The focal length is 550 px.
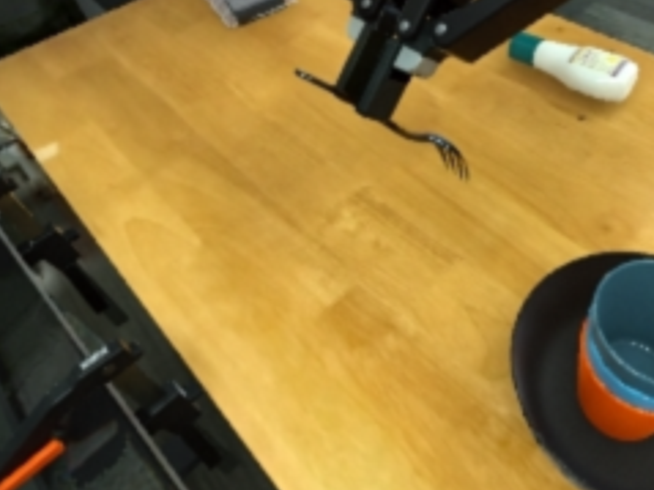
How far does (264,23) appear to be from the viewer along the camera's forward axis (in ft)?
2.53

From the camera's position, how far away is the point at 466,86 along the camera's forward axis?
1.986 feet

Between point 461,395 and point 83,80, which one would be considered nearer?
point 461,395

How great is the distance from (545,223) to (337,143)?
0.24 meters

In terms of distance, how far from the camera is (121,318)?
0.67 m

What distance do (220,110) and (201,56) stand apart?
131 millimetres

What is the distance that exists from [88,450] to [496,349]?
280mm

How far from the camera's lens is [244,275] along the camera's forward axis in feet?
1.69

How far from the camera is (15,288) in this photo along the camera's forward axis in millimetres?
486

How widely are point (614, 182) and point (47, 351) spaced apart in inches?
19.21

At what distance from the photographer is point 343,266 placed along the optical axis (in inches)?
19.55

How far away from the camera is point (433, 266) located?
0.47 m

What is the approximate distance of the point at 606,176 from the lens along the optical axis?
0.49 m

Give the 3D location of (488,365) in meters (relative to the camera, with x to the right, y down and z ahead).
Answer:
(0.130, 0.088, 0.413)

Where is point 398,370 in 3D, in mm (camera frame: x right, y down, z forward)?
(63, 91, 429)
